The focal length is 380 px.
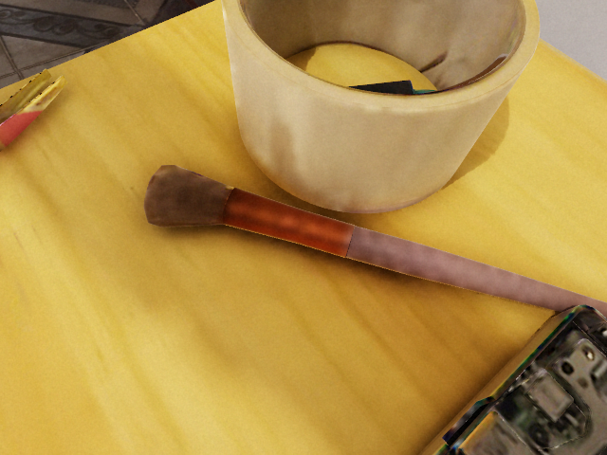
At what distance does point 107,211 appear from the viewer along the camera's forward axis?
0.412 ft

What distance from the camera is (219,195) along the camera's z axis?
11.7cm

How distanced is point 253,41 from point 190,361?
0.283ft

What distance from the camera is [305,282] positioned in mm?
116

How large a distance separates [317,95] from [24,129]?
11.8 cm

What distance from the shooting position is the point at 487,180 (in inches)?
5.32

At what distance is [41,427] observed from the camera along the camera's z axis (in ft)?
0.316

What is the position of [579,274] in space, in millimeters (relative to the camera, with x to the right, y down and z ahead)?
(88, 15, 119)

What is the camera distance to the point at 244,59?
0.097 meters

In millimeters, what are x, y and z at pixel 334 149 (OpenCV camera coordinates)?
(8, -21, 100)

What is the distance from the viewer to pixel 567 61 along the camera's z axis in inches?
6.52

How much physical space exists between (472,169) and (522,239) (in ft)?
0.099

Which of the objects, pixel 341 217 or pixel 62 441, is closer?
pixel 62 441

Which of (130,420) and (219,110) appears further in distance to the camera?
(219,110)

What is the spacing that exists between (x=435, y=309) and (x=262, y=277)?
0.175 feet

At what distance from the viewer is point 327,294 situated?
11.4cm

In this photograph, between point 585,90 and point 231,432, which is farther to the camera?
point 585,90
